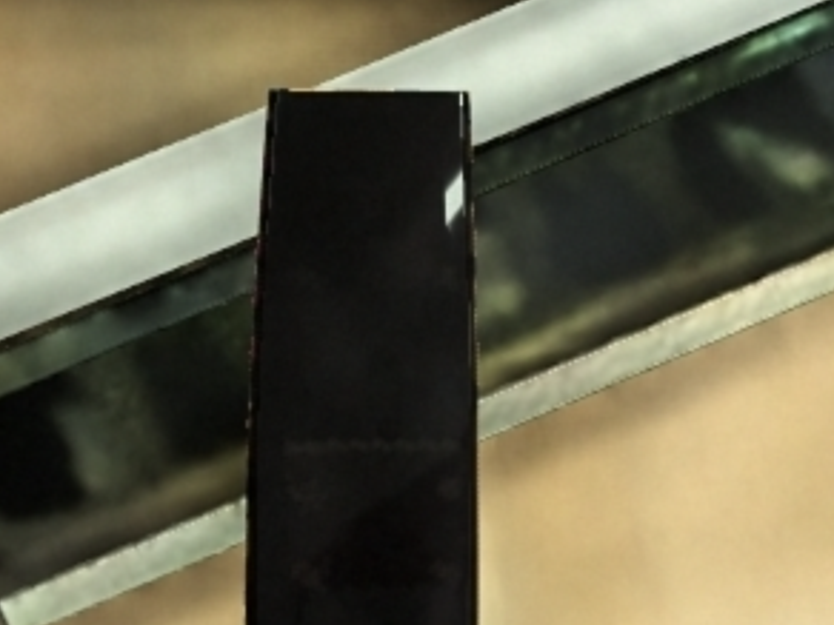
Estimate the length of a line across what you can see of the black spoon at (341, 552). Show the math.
Actual size ≈ 2.1 cm
Opposite edges: (245, 550), (479, 555)
Size in pixels = √((479 − 245)² + (555 − 550)²) = 234 px
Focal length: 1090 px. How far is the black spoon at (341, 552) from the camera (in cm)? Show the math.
Depth = focal length × actual size / size in pixels = 1090 × 2.1 / 234 = 9.8 cm
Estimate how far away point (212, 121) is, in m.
0.17
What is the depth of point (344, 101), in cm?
8.5
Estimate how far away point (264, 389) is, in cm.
9.2
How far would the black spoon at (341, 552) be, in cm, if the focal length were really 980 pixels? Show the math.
Depth = focal length × actual size / size in pixels = 980 × 2.1 / 234 = 8.8 cm
